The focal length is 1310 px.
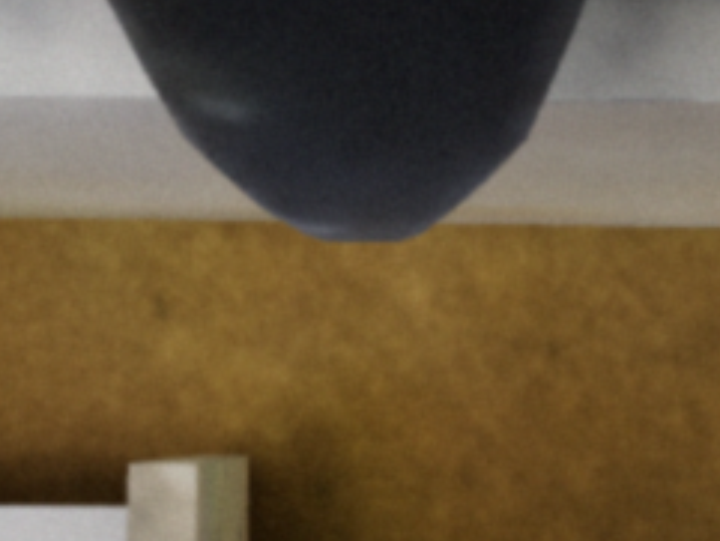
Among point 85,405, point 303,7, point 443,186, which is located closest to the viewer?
point 303,7

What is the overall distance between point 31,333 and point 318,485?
11.8 cm

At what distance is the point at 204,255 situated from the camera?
18.76 inches

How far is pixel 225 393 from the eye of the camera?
1.547 feet

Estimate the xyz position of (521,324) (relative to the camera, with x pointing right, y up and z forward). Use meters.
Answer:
(0.059, -0.020, 0.475)

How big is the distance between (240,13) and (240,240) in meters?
0.415

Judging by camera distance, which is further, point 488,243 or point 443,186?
point 488,243

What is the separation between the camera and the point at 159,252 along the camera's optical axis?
0.477m

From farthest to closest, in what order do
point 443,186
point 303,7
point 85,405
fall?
1. point 85,405
2. point 443,186
3. point 303,7

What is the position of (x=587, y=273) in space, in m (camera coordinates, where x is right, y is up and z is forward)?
(0.083, -0.001, 0.477)

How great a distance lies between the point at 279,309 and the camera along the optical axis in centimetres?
47.5

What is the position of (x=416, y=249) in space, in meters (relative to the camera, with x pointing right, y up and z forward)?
(0.021, 0.008, 0.478)

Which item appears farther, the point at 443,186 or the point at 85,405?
the point at 85,405

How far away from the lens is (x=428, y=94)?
0.076 meters

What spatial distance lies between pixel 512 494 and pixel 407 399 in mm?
51

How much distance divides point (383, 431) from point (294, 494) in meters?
0.039

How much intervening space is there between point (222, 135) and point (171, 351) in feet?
1.287

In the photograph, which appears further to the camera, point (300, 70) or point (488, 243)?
point (488, 243)

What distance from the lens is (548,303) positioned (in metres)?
0.476

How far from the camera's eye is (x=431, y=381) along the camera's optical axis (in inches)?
18.60

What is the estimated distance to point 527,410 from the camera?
1.548ft

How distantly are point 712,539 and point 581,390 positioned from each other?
0.071 meters

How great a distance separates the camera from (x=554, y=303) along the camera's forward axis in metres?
0.476
